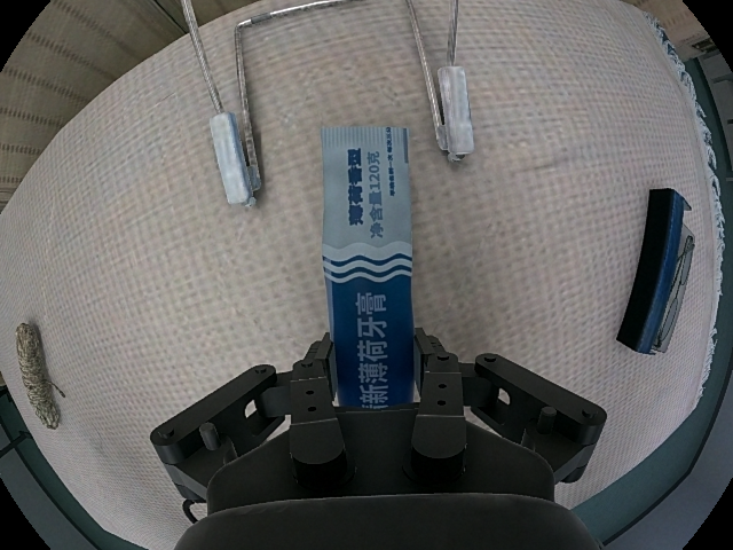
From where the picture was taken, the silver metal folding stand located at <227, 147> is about 0.15 meters away.
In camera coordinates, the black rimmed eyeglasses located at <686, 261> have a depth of 0.19 meters.
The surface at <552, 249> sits 0.20 meters from the camera.
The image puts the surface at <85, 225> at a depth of 0.19 meters.
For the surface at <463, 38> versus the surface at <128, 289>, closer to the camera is the surface at <463, 38>.
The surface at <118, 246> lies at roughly 0.20 meters from the camera.
